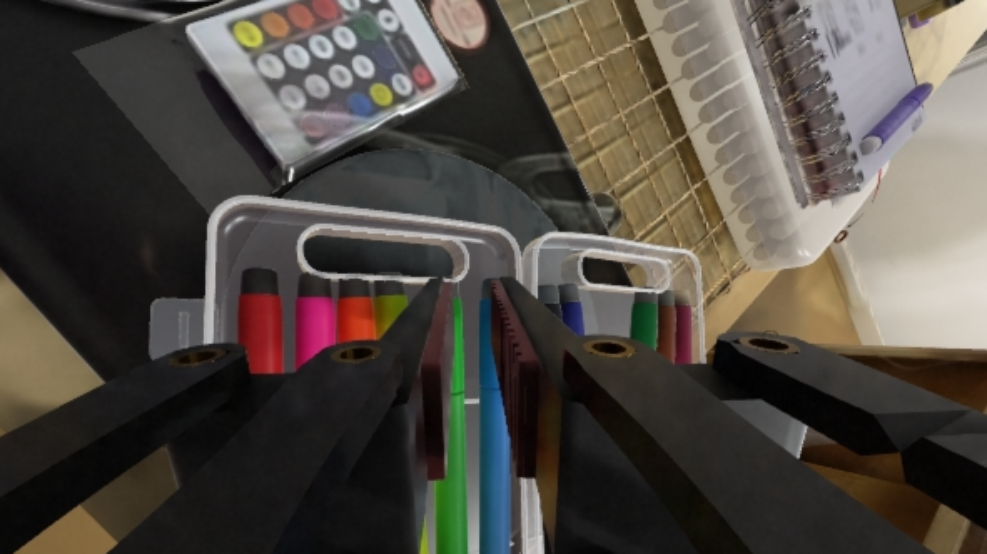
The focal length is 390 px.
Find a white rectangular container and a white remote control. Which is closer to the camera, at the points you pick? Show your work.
White rectangular container: pixel (685, 39), depth ≈ 24.6 cm
White remote control: pixel (299, 94), depth ≈ 13.4 cm
Compare the depths: 13.4 < 24.6
Answer: white remote control
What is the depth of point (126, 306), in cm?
11.9
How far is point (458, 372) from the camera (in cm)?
13.7
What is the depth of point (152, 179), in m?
0.123
